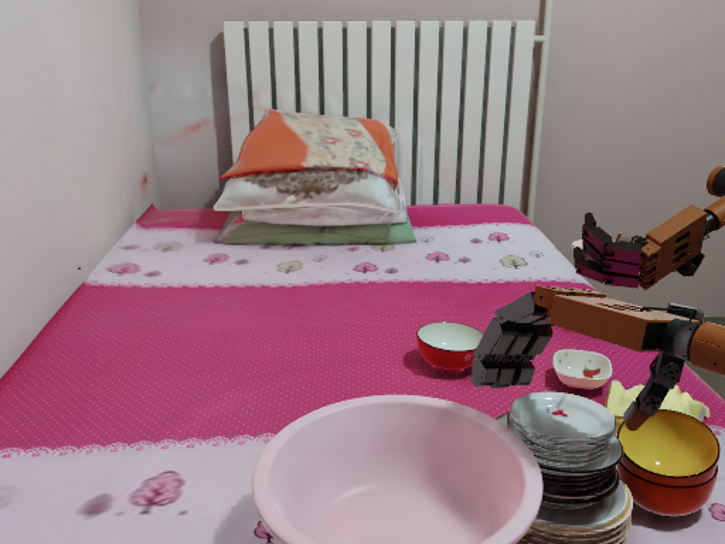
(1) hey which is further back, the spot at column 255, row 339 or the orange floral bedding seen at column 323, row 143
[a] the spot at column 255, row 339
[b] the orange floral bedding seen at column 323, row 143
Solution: [b]
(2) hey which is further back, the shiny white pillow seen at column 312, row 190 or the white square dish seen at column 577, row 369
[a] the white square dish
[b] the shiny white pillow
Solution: [b]
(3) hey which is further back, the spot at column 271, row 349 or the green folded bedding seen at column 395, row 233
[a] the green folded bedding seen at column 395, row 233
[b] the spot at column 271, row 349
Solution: [a]
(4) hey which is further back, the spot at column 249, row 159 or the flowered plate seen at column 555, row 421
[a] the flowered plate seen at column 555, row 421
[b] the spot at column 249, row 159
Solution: [b]
